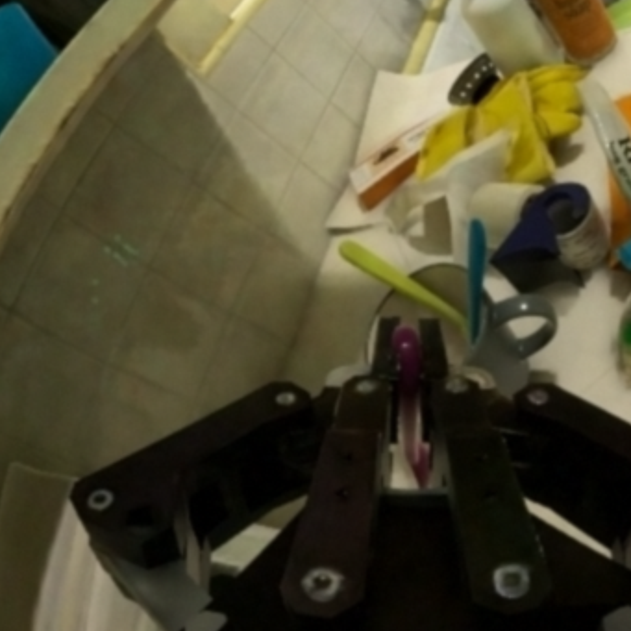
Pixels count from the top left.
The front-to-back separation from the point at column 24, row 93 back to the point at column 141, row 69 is 27.4 centimeters.
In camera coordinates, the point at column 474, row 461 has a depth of 8.2 centimeters.
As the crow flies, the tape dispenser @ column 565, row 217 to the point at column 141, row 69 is 45.7 centimeters.
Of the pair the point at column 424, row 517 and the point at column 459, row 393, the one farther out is the point at column 459, row 393.
